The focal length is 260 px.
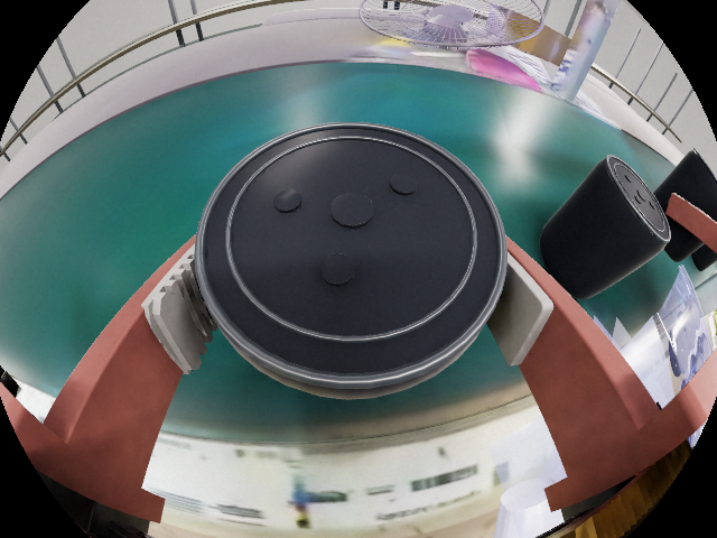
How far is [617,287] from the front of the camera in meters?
0.15

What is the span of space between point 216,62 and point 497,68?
19.94 inches

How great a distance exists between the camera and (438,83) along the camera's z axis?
0.929 feet

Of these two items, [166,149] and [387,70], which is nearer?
[166,149]

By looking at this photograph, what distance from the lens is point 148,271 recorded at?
5.62 inches

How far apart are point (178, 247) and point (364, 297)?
0.552ft

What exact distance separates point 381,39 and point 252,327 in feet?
1.85

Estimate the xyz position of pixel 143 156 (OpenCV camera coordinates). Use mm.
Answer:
(-237, -124, 202)

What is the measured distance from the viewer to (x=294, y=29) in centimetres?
41.8

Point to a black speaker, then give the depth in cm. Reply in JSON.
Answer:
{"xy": [362, 224], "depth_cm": 4.9}

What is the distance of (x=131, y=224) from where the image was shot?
6.32 inches

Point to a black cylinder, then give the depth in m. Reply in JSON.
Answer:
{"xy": [573, 252], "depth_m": 0.127}

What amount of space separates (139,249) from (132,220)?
39 mm

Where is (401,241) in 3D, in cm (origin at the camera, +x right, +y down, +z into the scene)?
(0.8, -0.5, 4.9)

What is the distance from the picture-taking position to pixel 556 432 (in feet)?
0.11

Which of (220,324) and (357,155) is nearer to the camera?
(220,324)

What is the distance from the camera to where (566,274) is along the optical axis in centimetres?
13.7

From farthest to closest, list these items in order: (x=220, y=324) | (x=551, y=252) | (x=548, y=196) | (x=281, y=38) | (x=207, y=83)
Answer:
(x=281, y=38)
(x=207, y=83)
(x=548, y=196)
(x=551, y=252)
(x=220, y=324)

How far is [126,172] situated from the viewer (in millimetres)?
192
